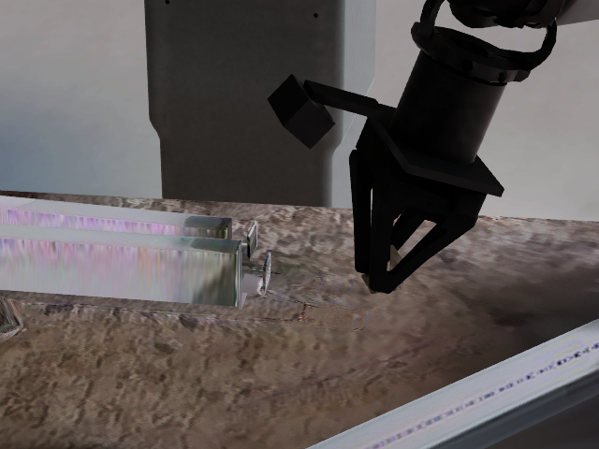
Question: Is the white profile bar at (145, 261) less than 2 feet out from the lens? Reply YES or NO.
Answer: NO.

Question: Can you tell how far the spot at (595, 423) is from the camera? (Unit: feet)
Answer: Depth: 3.7 feet.

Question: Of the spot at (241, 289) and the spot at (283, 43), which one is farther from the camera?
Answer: The spot at (283, 43), by depth.

